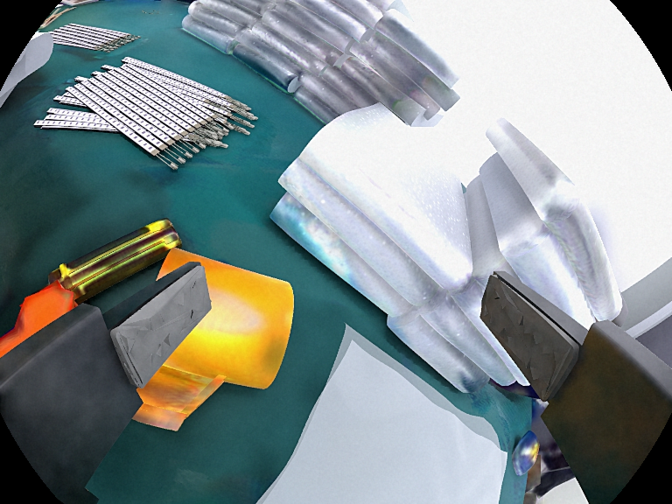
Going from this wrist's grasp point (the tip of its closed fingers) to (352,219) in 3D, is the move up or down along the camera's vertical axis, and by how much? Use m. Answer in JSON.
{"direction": "up", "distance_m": 0.043}

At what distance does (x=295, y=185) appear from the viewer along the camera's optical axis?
228 millimetres

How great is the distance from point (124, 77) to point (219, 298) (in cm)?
40.6

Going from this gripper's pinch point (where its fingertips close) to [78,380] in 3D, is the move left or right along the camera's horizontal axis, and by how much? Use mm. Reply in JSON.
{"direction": "left", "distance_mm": 47}

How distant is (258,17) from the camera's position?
1.263ft

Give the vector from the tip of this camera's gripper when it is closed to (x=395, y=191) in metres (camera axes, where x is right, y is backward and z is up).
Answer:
(0.051, -0.154, 0.068)

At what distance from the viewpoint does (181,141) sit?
259mm

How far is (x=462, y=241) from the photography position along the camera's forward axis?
264mm

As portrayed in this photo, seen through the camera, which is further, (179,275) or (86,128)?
(86,128)

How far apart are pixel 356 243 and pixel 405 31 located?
38.5 cm

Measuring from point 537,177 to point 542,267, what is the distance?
91 mm

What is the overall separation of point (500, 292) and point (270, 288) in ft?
0.45

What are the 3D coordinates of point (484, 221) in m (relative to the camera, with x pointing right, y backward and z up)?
(0.190, -0.290, 0.039)

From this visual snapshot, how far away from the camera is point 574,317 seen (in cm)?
17.4

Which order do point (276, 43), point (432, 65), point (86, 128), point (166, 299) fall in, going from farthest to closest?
point (276, 43)
point (432, 65)
point (86, 128)
point (166, 299)

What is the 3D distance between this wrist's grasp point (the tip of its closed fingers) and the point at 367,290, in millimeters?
220

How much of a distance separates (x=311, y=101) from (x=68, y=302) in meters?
0.53

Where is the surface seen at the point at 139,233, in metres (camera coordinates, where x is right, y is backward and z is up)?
(-0.167, -0.174, 0.016)

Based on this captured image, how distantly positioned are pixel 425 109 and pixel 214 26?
533 millimetres

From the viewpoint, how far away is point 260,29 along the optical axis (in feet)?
1.28

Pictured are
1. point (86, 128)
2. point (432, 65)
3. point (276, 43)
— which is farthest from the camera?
point (276, 43)

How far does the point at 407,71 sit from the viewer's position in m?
0.39

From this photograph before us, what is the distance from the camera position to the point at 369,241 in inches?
9.56

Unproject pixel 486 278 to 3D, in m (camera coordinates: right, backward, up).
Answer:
(0.145, -0.217, -0.026)

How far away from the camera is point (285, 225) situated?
267mm

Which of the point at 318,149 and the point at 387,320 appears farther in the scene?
the point at 387,320
